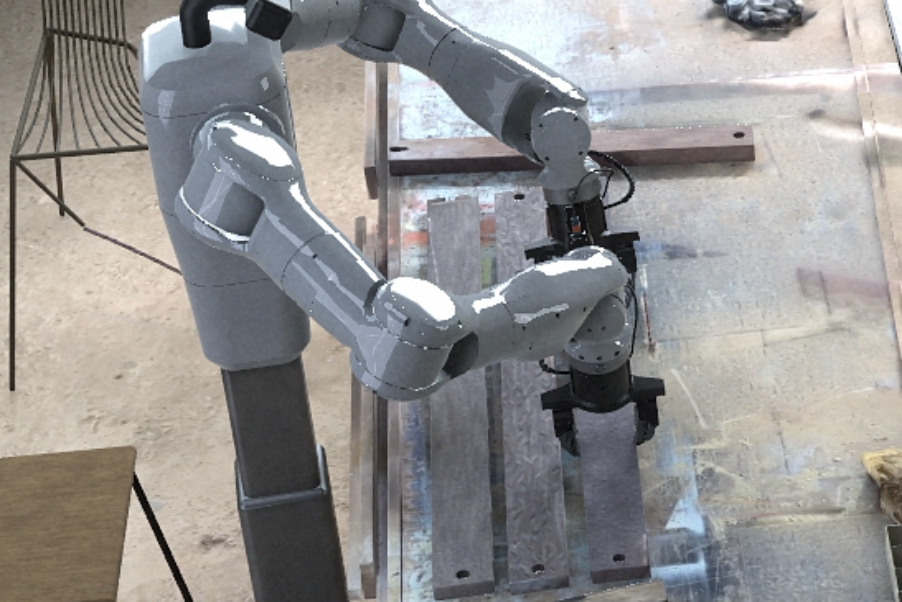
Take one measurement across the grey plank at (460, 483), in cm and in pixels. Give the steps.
Actual size ≈ 7.5 cm
Edges: (430, 484), (491, 483)
Size in pixels = √((491 - 430)² + (484 - 483)²) = 61 px
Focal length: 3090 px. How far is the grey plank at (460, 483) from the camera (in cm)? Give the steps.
Depth = focal length × actual size / size in pixels = 3090 × 7.5 / 61 = 379.9 cm
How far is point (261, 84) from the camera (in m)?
3.558
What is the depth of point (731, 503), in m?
3.710
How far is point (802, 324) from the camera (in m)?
4.011
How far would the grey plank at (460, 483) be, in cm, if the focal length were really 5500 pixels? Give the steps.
Depth = focal length × actual size / size in pixels = 5500 × 7.5 / 61 = 676.2 cm
